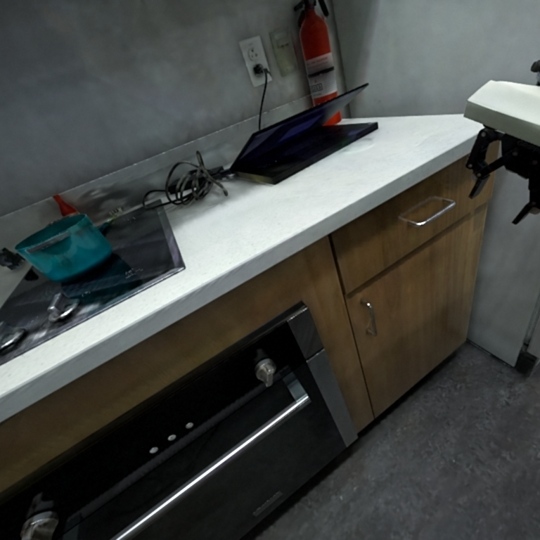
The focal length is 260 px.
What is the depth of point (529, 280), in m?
0.739
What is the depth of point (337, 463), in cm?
89.2
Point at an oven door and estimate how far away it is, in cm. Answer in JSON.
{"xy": [253, 453], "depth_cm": 55.6}
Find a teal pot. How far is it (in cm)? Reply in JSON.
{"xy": [72, 243], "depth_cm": 43.2}
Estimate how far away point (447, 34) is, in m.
0.607
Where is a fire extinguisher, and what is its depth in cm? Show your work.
Pixel: (312, 44)
Opposite edges: (303, 54), (331, 48)
Apparent span = √((331 - 303)² + (54 - 48)²) = 29 px
Actual span ≈ 8.5 cm
Depth = focal length × actual span / apparent span = 260 × 8.5 / 29 = 76.2 cm
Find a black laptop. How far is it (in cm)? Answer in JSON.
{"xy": [257, 161], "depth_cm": 71.7}
